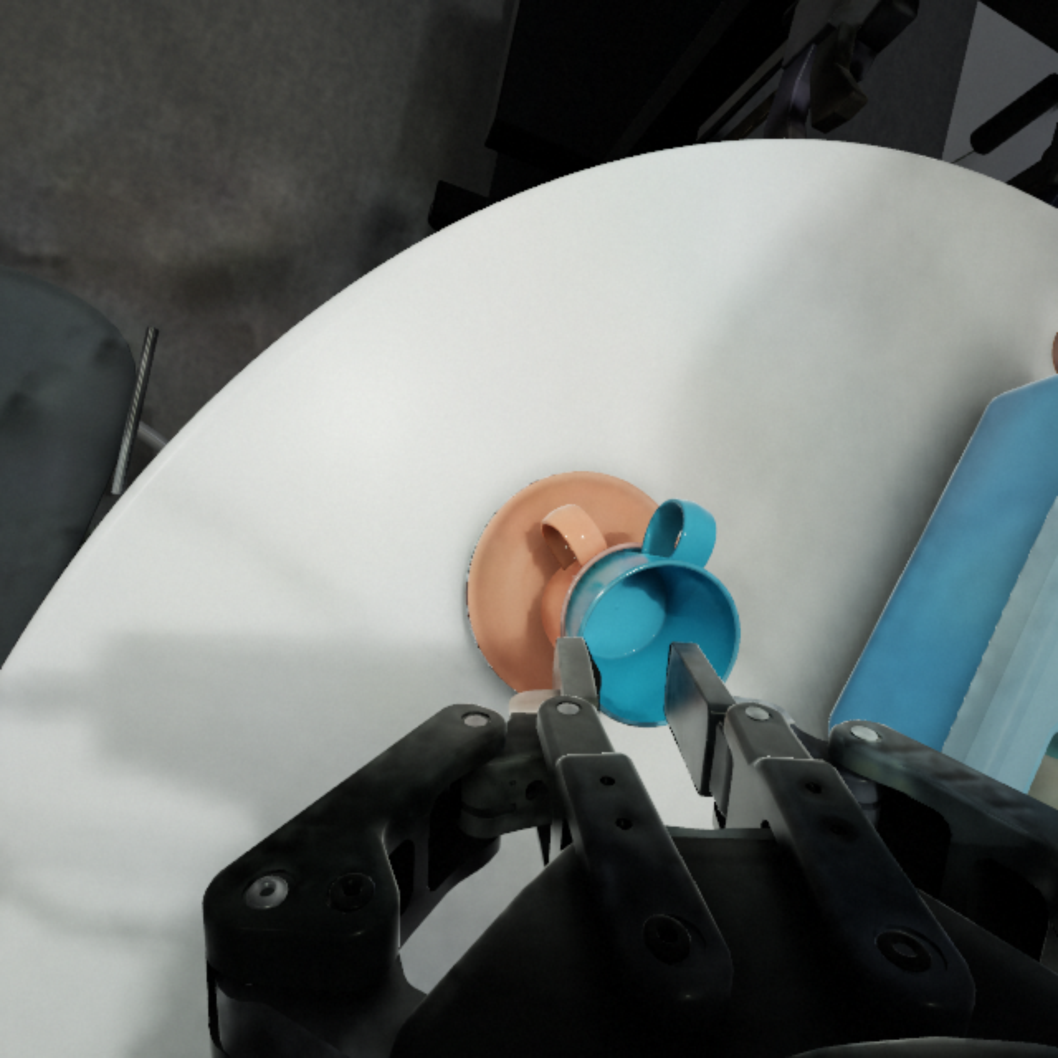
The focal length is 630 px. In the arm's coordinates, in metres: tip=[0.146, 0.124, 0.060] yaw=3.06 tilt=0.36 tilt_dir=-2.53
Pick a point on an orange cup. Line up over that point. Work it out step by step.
Orange cup: at (574, 529)
Where the gripper would land: (576, 648)
Error right in the picture ≈ 0.007 m
Error up in the picture ≈ 0.039 m
Picture right, in the arm's axes = (cos(yaw), sin(yaw)) = (cos(3.06), sin(3.06)) = (-0.997, 0.082)
Picture up, in the arm's axes = (-sin(yaw), cos(yaw)) = (-0.082, -0.997)
Move = error right × picture right + error up × picture up = 0.007 × (-0.997, 0.082) + 0.039 × (-0.082, -0.997) = (-0.010, -0.038) m
New position = tip + move = (0.146, 0.124) + (-0.010, -0.038) = (0.136, 0.086) m
Length of the move = √((-0.010)² + (-0.038)²) = 0.039 m
Lined up to begin with (within 0.02 m)? 0.039 ≥ 0.02, so no
